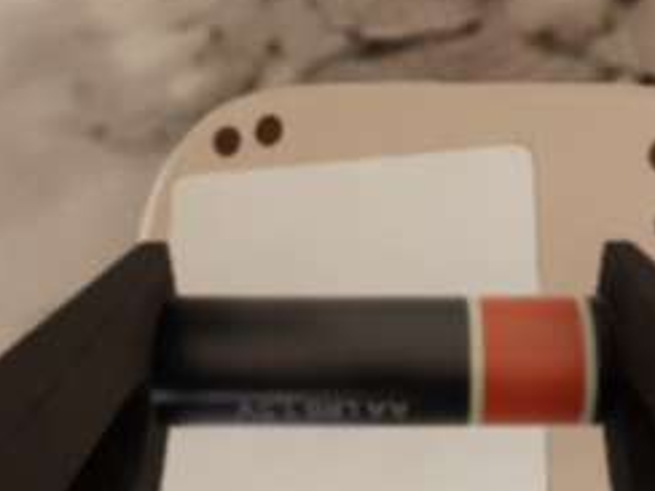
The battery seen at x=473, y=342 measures 1.4 cm across.
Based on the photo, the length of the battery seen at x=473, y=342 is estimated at 4.8 cm.
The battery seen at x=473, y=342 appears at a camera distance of 10.2 cm.
